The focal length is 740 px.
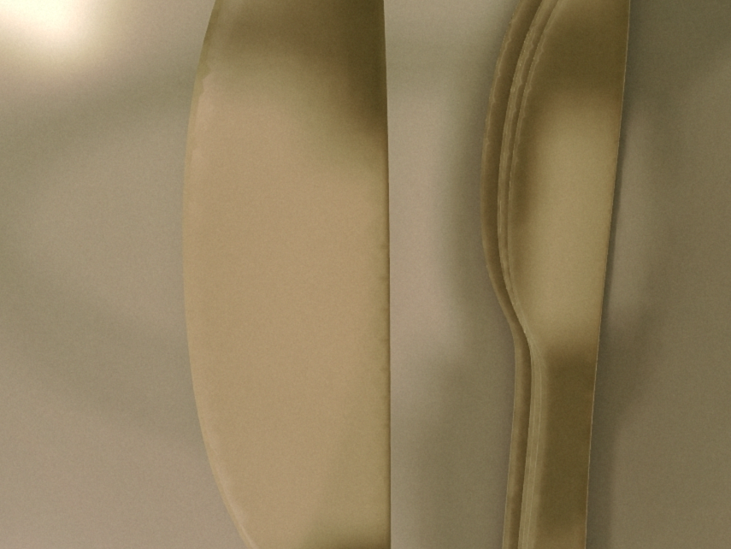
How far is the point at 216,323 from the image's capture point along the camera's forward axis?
0.062 meters

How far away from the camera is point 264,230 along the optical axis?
5.9 cm

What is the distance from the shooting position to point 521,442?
14.3cm

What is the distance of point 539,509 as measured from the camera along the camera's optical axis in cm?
13.7

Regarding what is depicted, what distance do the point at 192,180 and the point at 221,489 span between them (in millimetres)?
29

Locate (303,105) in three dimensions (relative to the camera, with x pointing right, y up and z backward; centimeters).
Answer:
(-0.5, 1.3, -5.6)

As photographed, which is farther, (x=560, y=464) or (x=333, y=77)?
(x=560, y=464)

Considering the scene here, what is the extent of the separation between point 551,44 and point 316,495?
7.7 centimetres

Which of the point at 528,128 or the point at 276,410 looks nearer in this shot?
the point at 276,410

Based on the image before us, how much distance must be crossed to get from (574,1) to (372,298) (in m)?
0.072

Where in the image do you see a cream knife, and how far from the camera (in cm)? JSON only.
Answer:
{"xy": [279, 276], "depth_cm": 6.1}

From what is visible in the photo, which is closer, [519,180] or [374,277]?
[374,277]

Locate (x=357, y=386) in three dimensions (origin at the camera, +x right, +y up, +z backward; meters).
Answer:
(-0.001, -0.010, -0.064)

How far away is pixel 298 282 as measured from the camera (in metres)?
0.061

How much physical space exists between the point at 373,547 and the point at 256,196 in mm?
35

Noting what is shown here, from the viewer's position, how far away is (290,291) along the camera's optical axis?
6.1 cm

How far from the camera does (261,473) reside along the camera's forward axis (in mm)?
68

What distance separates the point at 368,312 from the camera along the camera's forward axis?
6.2cm
